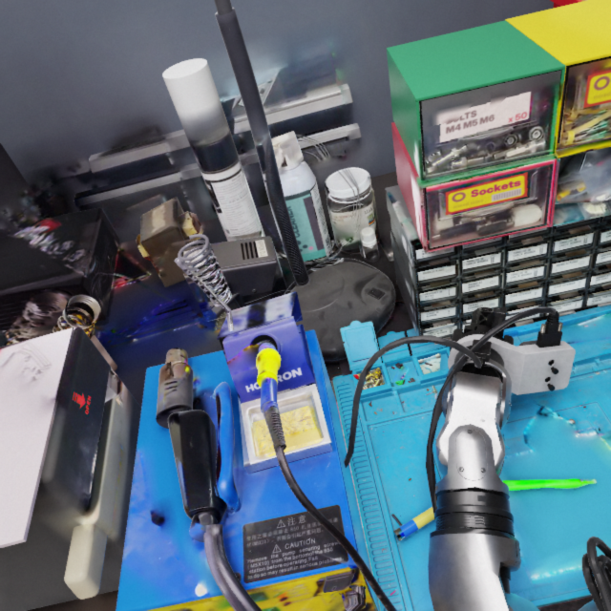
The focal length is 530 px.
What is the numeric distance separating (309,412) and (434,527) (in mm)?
184

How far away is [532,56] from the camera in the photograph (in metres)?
0.476

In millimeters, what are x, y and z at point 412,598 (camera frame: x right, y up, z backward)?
(99, -270, -490)

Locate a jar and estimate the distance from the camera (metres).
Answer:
(352, 185), 0.791 metres

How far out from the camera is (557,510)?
0.517 m

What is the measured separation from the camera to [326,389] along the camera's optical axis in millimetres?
516

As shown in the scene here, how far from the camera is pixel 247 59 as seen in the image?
56.3cm

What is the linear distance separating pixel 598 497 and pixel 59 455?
49.4cm

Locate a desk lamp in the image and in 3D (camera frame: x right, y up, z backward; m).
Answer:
[338, 305], at (0.046, 0.001, -0.738)

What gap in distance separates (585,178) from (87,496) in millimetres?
562

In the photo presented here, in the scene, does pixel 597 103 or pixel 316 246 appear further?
pixel 316 246

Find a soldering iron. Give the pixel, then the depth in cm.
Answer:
(271, 358), 45.3 cm

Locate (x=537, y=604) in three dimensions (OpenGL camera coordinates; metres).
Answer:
(0.203, -0.261, -0.464)

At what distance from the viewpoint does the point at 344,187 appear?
0.793 m

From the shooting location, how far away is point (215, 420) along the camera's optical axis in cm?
51.6

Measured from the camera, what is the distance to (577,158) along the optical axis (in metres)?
0.534

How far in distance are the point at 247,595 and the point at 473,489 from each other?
0.192m

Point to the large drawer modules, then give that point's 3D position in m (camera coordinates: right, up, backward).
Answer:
(452, 92), at (0.126, 0.184, -0.458)

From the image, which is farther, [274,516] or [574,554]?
[574,554]

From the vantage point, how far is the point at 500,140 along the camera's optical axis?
0.490m

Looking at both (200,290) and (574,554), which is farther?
(200,290)

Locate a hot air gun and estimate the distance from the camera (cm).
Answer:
(177, 395), 51.0 cm
